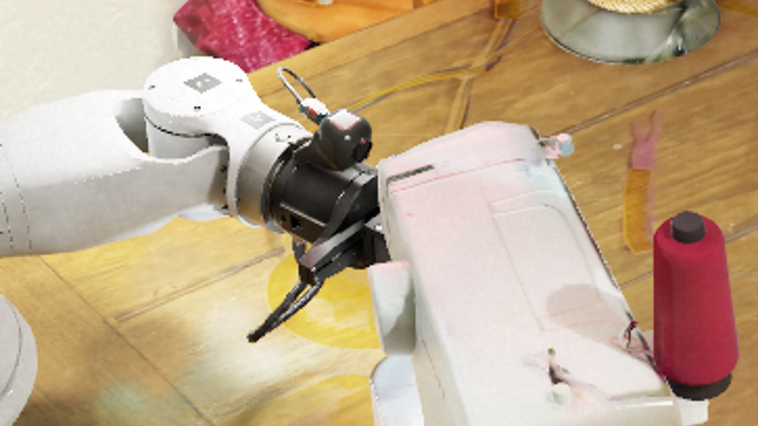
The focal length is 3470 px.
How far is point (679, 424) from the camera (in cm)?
206.7
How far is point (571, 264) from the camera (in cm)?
215.7
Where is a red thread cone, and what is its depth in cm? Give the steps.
Position in the image: (698, 314)
Endpoints: (654, 305), (732, 305)
Apparent size = 732 - 654 = 78 px
Physical size: about 4.7 cm
Depth = focal length * physical size / apparent size = 3470 * 4.7 / 78 = 209.1 cm
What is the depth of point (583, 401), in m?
2.053
